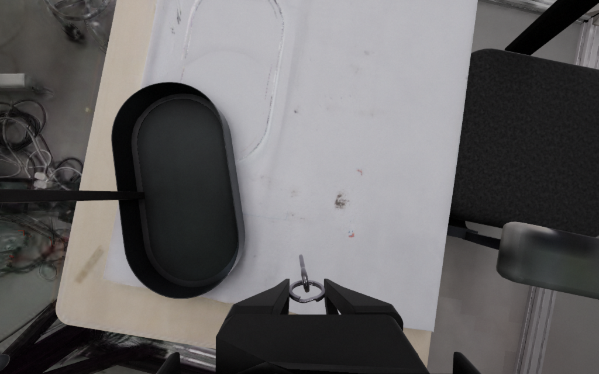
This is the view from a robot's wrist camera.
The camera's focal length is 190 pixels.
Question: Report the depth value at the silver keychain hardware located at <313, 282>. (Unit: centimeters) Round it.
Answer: 16 cm

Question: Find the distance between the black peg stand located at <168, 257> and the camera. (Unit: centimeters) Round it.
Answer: 28 cm

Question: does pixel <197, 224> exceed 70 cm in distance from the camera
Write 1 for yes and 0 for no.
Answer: 0

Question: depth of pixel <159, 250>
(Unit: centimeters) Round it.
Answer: 28 cm

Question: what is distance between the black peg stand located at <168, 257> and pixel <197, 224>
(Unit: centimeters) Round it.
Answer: 6 cm

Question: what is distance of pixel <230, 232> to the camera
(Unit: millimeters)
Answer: 282 mm

